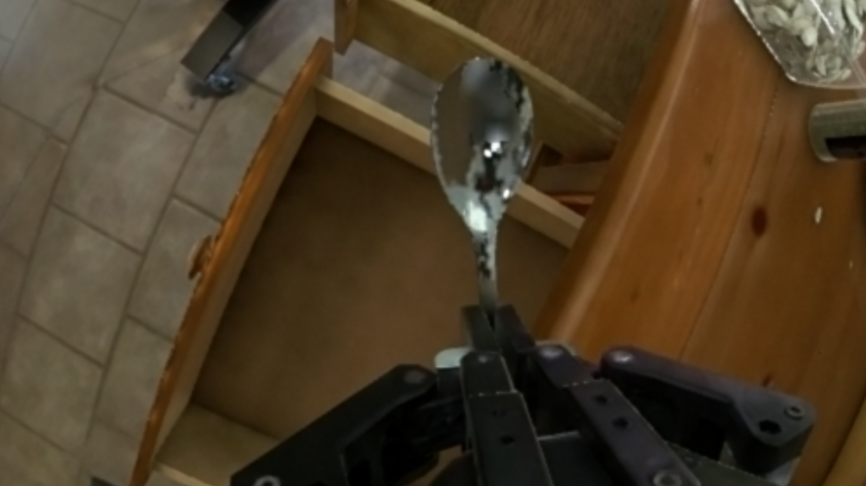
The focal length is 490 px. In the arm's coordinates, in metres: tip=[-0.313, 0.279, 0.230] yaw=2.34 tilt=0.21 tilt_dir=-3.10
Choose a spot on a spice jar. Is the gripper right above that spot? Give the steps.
Spice jar: at (840, 138)
Going straight down, the gripper lands at: (384, 243)
Offset right in the picture ≈ 0.284 m
Offset up in the picture ≈ 0.083 m
Picture right, in the arm's axes = (cos(yaw), sin(yaw)) = (cos(2.34), sin(2.34)) = (-0.696, 0.718)
Picture up, in the arm's axes = (-sin(yaw), cos(yaw)) = (-0.718, -0.696)
Move = offset right * picture right + offset up * picture up = 0.284 * (-0.696, 0.718) + 0.083 * (-0.718, -0.696) = (-0.257, 0.146) m
New position = tip + move = (-0.313, 0.279) + (-0.257, 0.146) = (-0.570, 0.425) m
Distance to move = sqrt((-0.257)^2 + 0.146^2) = 0.296 m
Lined up (within 0.02 m)? 0.296 >= 0.02, so no
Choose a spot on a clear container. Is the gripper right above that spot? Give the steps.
Clear container: at (786, 25)
Going straight down, the gripper lands at: (384, 243)
Offset right in the picture ≈ 0.223 m
Offset up in the picture ≈ 0.151 m
Picture right, in the arm's axes = (cos(yaw), sin(yaw)) = (cos(2.34), sin(2.34)) = (-0.696, 0.718)
Picture up, in the arm's axes = (-sin(yaw), cos(yaw)) = (-0.718, -0.696)
Move = offset right * picture right + offset up * picture up = 0.223 * (-0.696, 0.718) + 0.151 * (-0.718, -0.696) = (-0.264, 0.055) m
New position = tip + move = (-0.313, 0.279) + (-0.264, 0.055) = (-0.577, 0.334) m
Distance to move = sqrt((-0.264)^2 + 0.055^2) = 0.270 m
Lined up (within 0.02 m)? 0.270 >= 0.02, so no
